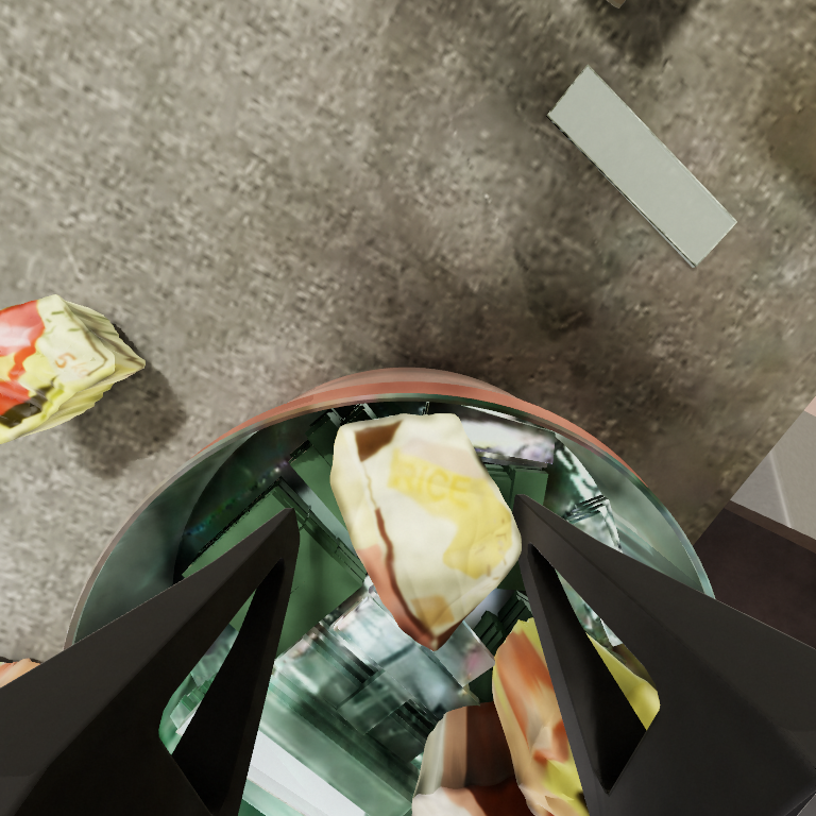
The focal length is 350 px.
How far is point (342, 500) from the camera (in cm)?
9.6
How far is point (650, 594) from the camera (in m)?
0.057
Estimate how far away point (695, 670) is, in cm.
4.5
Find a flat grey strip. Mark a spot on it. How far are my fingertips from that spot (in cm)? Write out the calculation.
Where the fingertips would meet: pixel (405, 517), depth ≈ 11.2 cm
Flat grey strip: pixel (595, 115), depth ≈ 14.9 cm
Forward = object depth − fingertip depth = 14.9 − 11.2 = 3.7 cm
Right of the fingertips ≈ 8.2 cm
Down from the fingertips ≈ -16.1 cm
Distance = √(forward² + right² + down²) = √(3.7² + 8.2² + (-16.1)²) = 18.4 cm
